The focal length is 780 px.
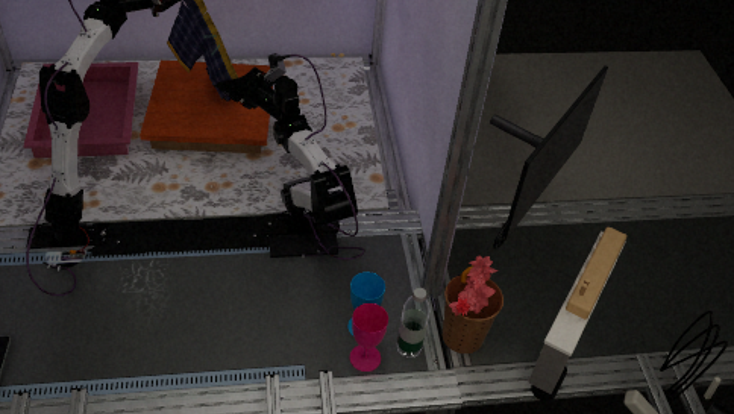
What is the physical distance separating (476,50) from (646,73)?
1525 millimetres

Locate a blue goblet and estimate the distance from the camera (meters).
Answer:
(366, 284), 1.852 meters

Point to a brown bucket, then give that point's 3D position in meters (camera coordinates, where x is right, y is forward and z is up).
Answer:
(476, 308), at (0.252, 1.786, -0.233)

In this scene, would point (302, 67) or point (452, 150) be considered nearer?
point (452, 150)

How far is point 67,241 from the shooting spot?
6.610ft

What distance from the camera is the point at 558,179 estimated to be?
7.636 feet

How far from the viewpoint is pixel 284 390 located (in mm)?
1785

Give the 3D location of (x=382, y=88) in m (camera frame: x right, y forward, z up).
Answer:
(0.054, 2.620, 0.398)

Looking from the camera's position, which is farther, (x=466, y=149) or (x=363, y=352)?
(x=363, y=352)

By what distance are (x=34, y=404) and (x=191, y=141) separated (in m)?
0.846

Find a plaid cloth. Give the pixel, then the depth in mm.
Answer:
(191, 41), 2251 mm

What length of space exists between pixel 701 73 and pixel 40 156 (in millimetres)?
2206

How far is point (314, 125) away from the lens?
7.928 feet

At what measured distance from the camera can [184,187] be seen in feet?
7.203

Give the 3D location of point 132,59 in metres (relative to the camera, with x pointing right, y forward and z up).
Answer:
(-0.779, 2.591, 0.489)

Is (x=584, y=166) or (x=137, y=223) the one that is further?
(x=584, y=166)

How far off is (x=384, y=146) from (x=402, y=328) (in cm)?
75.7

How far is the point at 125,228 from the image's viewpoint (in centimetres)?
208.0

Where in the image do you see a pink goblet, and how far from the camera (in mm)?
(373,319), 1797 mm

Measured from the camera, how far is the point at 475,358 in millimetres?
1877

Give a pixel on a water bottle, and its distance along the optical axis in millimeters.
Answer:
(410,345), 1819 millimeters

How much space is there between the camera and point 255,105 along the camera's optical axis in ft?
6.626
